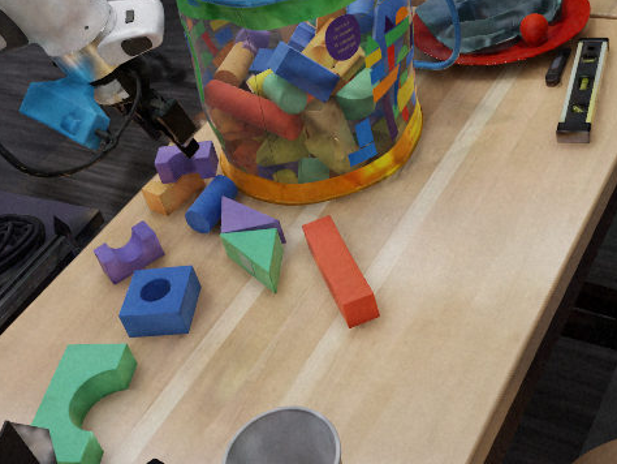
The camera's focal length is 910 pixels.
is the blue square block seen at (163, 287) thinner than 6.3 centimetres across
Answer: No
The long red block seen at (316, 235): how wide, in cm? Round it. Write numbers in words.
Answer: Four centimetres
Estimate depth: the green triangle block seen at (264, 252). In cm, please. Round it. Write numbers in words.
Answer: One hundred seven centimetres
